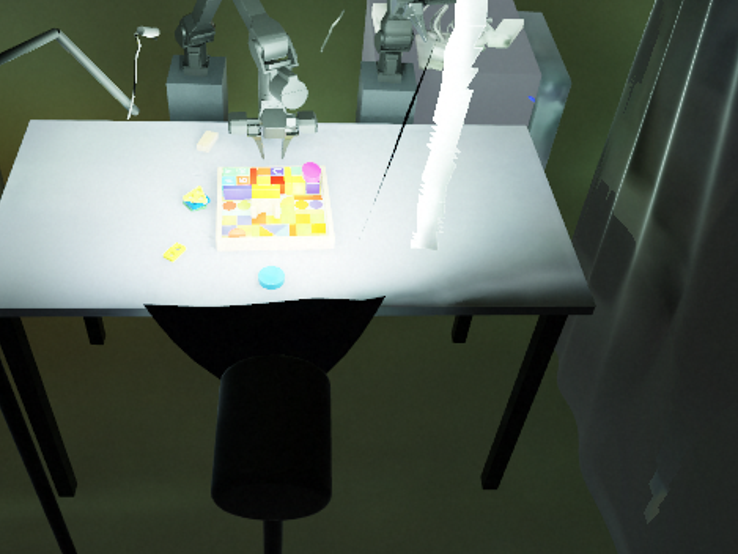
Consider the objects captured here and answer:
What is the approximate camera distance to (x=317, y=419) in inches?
31.82

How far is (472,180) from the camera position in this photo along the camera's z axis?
1.778m

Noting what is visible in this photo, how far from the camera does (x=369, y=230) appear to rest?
64.21 inches

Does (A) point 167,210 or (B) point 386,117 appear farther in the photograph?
(B) point 386,117

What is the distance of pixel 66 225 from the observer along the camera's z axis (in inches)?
61.53

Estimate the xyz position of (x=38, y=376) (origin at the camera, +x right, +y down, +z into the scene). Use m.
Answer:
(-0.706, 0.214, 1.641)

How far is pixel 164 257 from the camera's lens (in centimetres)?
151.8

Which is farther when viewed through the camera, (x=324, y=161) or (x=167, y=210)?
(x=324, y=161)

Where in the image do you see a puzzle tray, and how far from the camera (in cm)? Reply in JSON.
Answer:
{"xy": [304, 225], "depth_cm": 161.5}

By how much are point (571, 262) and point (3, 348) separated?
45.37 inches

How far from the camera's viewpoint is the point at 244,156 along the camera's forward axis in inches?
69.66

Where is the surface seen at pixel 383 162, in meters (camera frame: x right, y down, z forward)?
(0.032, -0.260, 1.795)

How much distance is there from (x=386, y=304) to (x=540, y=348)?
38.1cm

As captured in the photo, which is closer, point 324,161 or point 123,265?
point 123,265

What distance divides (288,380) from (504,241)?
0.924 m

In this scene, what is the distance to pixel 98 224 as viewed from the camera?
1574 mm

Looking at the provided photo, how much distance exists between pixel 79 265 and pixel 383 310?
0.593 meters

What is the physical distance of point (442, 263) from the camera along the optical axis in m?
1.581
